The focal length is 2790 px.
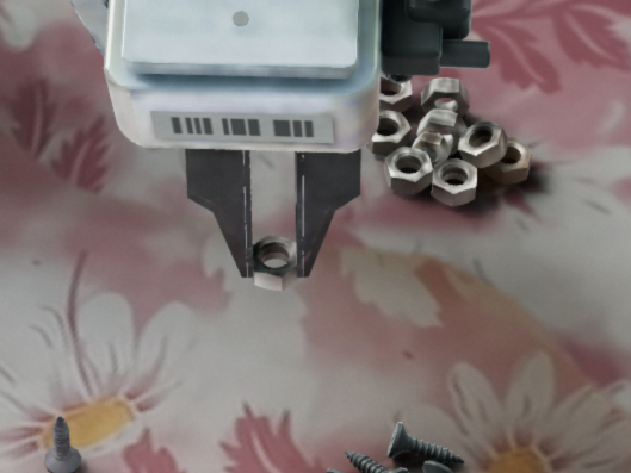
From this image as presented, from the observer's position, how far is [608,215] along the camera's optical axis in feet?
2.141

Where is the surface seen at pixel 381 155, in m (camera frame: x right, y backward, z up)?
(0.016, -0.664, 0.019)

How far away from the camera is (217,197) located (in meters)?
0.545

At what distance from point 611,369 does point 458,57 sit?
0.204 meters

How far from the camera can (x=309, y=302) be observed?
0.633 m

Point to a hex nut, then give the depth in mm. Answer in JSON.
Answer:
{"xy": [265, 277], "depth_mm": 571}

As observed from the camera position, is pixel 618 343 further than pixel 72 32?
No

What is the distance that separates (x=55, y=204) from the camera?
65.1 cm

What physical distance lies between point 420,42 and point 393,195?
227 millimetres

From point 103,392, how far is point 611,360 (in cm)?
11.4

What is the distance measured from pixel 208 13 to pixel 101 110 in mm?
251

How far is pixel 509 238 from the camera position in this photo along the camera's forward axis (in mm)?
647

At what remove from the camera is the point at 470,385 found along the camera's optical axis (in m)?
0.618

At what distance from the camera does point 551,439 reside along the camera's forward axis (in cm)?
60.8

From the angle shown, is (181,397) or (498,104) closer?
(181,397)

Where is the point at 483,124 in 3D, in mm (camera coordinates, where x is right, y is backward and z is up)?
(40, -656, 26)

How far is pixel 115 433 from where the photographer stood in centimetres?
60.6

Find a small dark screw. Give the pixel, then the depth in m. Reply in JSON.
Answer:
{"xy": [60, 458], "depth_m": 0.596}

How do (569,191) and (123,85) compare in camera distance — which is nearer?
(123,85)
